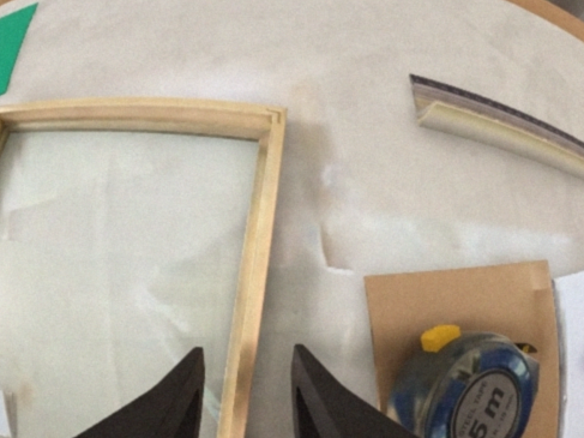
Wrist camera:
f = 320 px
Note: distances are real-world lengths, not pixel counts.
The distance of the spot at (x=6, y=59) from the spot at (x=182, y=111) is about 191 millimeters.
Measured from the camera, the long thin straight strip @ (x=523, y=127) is 192 millimeters away.
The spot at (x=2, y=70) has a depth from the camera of 163 millimeters.
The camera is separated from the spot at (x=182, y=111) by 148 millimeters.
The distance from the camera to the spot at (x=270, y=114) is 148 millimeters.
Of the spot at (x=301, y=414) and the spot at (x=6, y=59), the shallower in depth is the spot at (x=301, y=414).
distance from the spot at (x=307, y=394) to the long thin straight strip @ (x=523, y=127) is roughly 233 millimeters
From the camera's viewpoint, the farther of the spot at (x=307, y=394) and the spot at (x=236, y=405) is the spot at (x=236, y=405).
